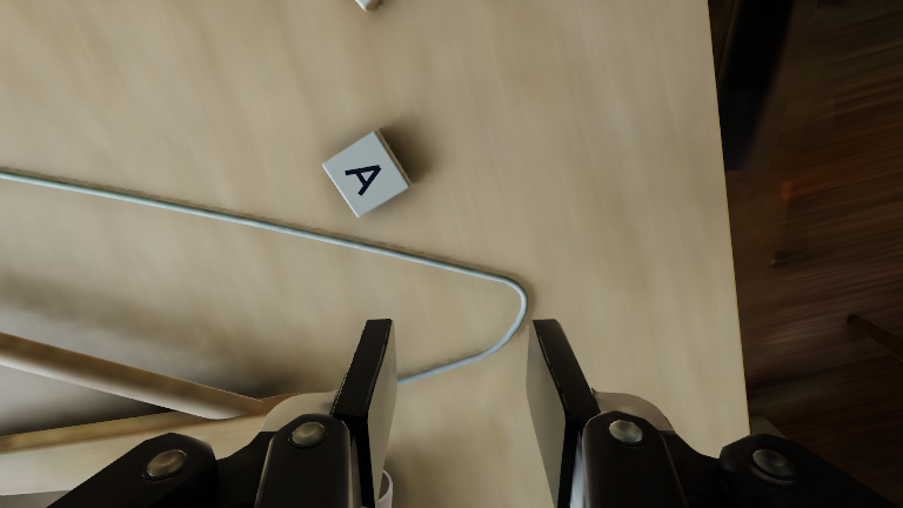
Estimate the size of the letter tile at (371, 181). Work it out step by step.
Physical size ≈ 1.9 cm
Endpoints: (349, 145), (384, 202)
Size in the image = sqrt((384 - 349)^2 + (202 - 145)^2) = 67 px
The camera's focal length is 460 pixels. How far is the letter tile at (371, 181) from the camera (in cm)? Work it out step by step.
Depth = focal length * physical size / size in the image = 460 * 1.9 / 67 = 13.0 cm
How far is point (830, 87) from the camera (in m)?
0.83
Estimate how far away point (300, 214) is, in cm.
14.6
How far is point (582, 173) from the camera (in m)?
0.14
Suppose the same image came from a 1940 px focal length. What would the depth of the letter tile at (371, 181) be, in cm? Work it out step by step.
Depth = focal length * physical size / size in the image = 1940 * 1.9 / 67 = 55.0 cm
